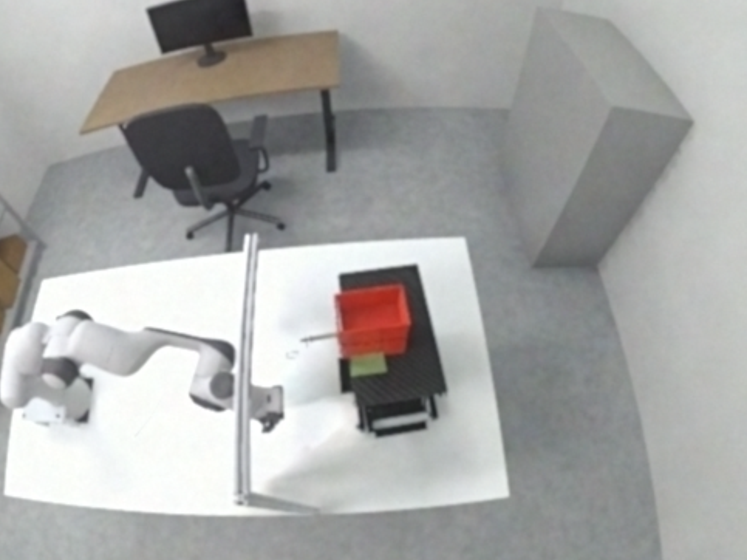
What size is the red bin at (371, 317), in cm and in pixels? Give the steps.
Actual size ≈ 16.7 cm
Edge pixels: (335, 320), (407, 311)
Apparent size = √((407 - 335)² + (320 - 311)²) = 73 px
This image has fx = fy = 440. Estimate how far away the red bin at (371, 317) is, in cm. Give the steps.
Depth = focal length × actual size / apparent size = 440 × 16.7 / 73 = 100.7 cm
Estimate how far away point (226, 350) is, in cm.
103.9
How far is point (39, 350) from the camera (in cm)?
87.2
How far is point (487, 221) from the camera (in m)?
2.55
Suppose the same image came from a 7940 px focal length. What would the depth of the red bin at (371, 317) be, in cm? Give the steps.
Depth = focal length × actual size / apparent size = 7940 × 16.7 / 73 = 1816.4 cm
